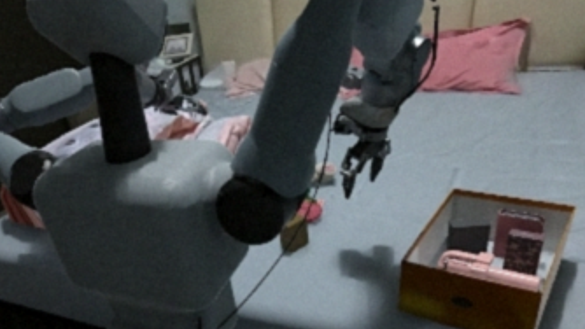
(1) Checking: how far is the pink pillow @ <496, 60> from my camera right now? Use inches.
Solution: ~80.2 inches
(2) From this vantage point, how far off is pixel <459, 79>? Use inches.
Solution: ~81.2 inches
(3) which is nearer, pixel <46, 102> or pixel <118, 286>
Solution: Pixel <118, 286>
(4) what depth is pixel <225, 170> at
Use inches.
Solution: ~25.5 inches
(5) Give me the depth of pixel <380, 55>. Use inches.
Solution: ~29.5 inches
